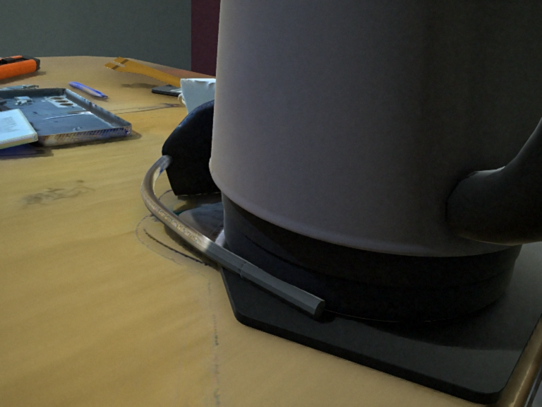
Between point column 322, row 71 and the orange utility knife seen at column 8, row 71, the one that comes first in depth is point column 322, row 71.
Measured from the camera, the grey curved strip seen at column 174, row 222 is 19.1 cm away.
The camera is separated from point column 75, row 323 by 14.8 cm.
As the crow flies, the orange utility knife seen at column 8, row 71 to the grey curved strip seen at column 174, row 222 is 45.9 cm.
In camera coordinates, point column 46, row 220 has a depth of 21.4 cm.
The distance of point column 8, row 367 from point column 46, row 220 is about 9.8 cm.
